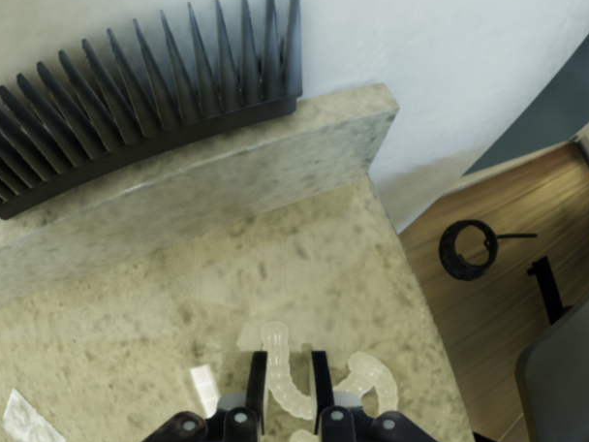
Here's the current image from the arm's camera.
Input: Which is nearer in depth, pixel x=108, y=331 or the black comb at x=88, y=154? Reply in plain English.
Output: The black comb at x=88, y=154 is nearer.
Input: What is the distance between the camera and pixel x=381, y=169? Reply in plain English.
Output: About 25.0 cm.
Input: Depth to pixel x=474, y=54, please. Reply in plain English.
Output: The camera is 13.9 cm from pixel x=474, y=54.
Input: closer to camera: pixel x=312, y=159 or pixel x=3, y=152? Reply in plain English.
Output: Pixel x=3, y=152 sits closer.
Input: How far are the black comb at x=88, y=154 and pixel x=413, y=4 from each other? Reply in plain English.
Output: Somewhere around 14.0 cm.
